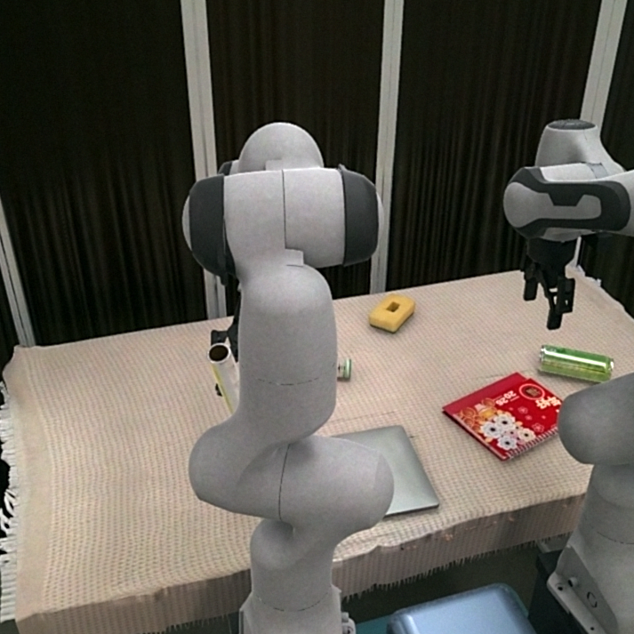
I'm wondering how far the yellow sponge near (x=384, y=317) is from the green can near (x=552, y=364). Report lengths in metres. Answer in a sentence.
The real-world distance between the green can near (x=552, y=364) and the yellow sponge near (x=384, y=317) is approximately 0.38m.

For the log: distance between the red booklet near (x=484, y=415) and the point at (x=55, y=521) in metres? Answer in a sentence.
The distance of the red booklet near (x=484, y=415) from the point at (x=55, y=521) is about 0.81m.

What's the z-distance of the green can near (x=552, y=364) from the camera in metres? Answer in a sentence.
The estimated depth of the green can near (x=552, y=364) from the camera is 1.77m.

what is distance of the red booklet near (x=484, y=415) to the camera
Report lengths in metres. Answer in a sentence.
The z-distance from the camera to the red booklet near (x=484, y=415) is 1.67m.

